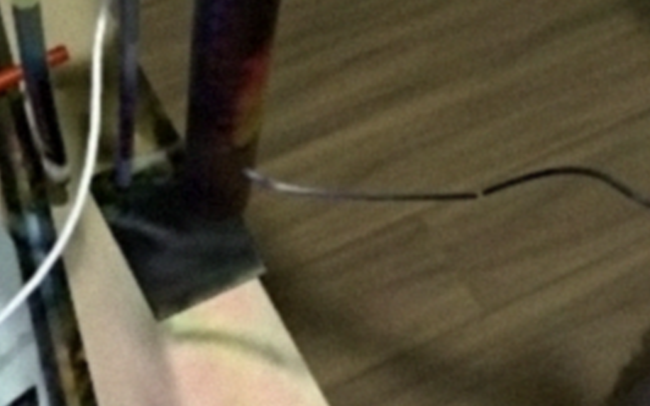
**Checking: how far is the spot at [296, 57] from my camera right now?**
~161cm

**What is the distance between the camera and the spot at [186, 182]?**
~57cm

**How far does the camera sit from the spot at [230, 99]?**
~48cm

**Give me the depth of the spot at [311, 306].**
~144cm

